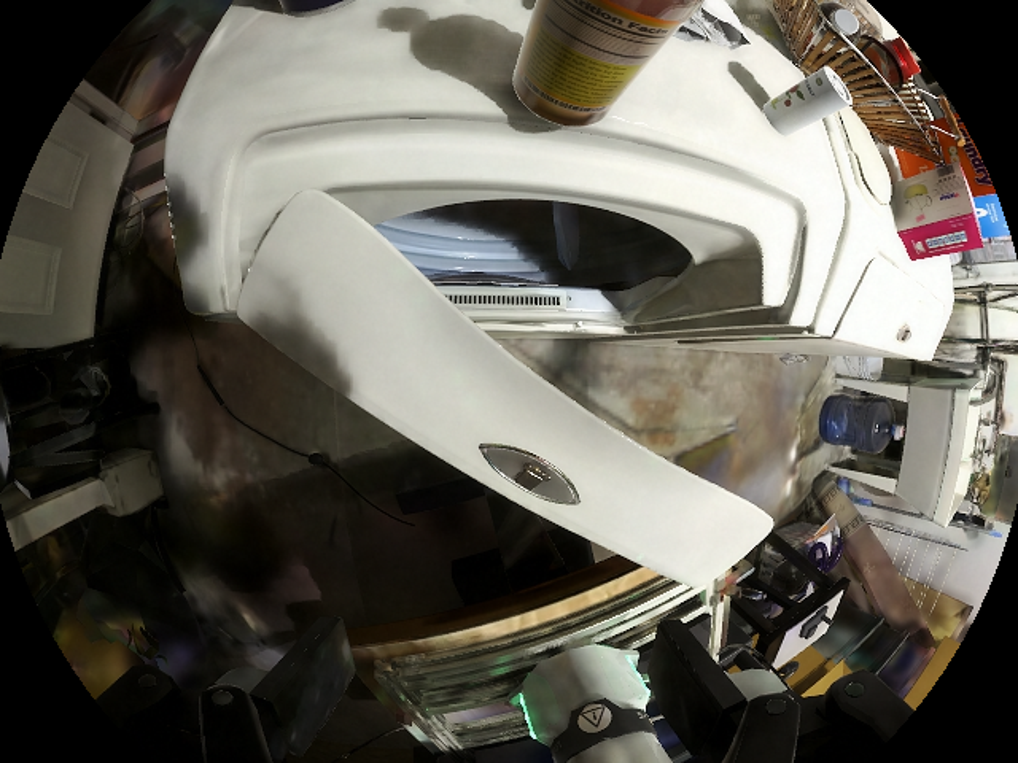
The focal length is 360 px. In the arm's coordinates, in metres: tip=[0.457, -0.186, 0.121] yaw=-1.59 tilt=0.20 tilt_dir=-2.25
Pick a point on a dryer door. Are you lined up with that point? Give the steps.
Dryer door: at (511, 444)
Where the gripper would land: (466, 459)
Gap right in the image ≈ 0.031 m
Gap up in the image ≈ 0.016 m
Image right, in the arm's axes = (cos(yaw), sin(yaw)) = (cos(-1.59), sin(-1.59)) = (-0.019, -1.000)
Image up, in the arm's axes = (-sin(yaw), cos(yaw)) = (1.000, -0.019)
Move = gap right · image right + gap up · image up = 0.031 · (-0.019, -1.000) + 0.016 · (1.000, -0.019) = (0.015, -0.031) m
Target = tip + move = (0.457, -0.186) + (0.015, -0.031) = (0.472, -0.217) m
Distance to move = √(0.015² + (-0.031)²) = 0.034 m
Lined up (within 0.02 m)? 0.034 ≥ 0.02, so no
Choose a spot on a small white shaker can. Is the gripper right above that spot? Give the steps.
Small white shaker can: at (800, 100)
Where the gripper would land: (466, 459)
Gap right in the image ≈ 0.279 m
Gap up in the image ≈ 0.318 m
Image right, in the arm's axes = (cos(yaw), sin(yaw)) = (cos(-1.59), sin(-1.59)) = (-0.019, -1.000)
Image up, in the arm's axes = (-sin(yaw), cos(yaw)) = (1.000, -0.019)
Move = gap right · image right + gap up · image up = 0.279 · (-0.019, -1.000) + 0.318 · (1.000, -0.019) = (0.313, -0.285) m
Target = tip + move = (0.457, -0.186) + (0.313, -0.285) = (0.770, -0.471) m
Distance to move = √(0.313² + (-0.285)²) = 0.423 m
Lined up (within 0.02 m)? 0.423 ≥ 0.02, so no
